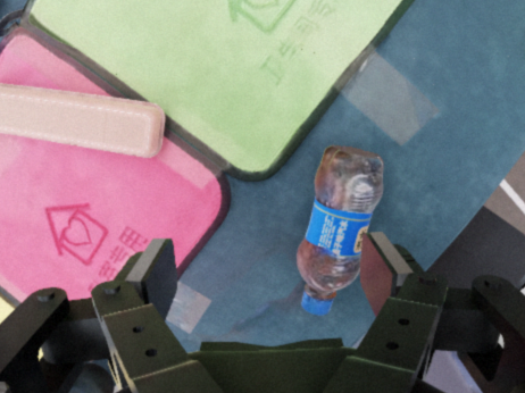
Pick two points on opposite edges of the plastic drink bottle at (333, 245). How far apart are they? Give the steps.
Actual size ≈ 14.2 cm
Edges: (320, 299), (357, 148)
Apparent size = sqrt((357 - 320)^2 + (299 - 148)^2) = 155 px
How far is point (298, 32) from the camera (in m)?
0.346
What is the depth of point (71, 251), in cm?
41.0
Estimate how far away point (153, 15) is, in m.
0.346
